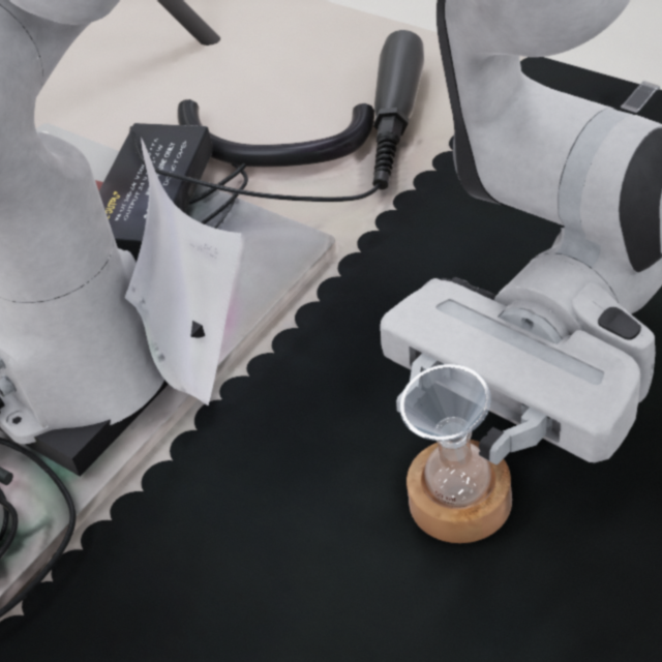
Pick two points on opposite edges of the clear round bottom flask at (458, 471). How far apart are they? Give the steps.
True span ≈ 5.0 cm
Edges: (425, 480), (489, 464)
Apparent span = √((489 − 425)² + (480 − 464)²) = 66 px
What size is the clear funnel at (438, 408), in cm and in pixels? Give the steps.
True span ≈ 6.4 cm
Edges: (414, 433), (475, 372)
Apparent span = √((475 − 414)² + (433 − 372)²) = 86 px
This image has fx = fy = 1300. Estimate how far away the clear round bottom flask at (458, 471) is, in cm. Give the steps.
Distance from the camera = focal length × true span ÷ apparent span = 1300 × 5.0 ÷ 66 = 98.5 cm
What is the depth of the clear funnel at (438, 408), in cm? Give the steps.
Distance from the camera = focal length × true span ÷ apparent span = 1300 × 6.4 ÷ 86 = 96.7 cm
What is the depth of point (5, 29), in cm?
85.4
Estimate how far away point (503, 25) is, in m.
0.798
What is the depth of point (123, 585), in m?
1.021
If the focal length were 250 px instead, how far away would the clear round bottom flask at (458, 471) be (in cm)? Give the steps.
Distance from the camera = focal length × true span ÷ apparent span = 250 × 5.0 ÷ 66 = 18.9 cm
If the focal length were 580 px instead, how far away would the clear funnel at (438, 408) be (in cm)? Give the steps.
Distance from the camera = focal length × true span ÷ apparent span = 580 × 6.4 ÷ 86 = 43.2 cm
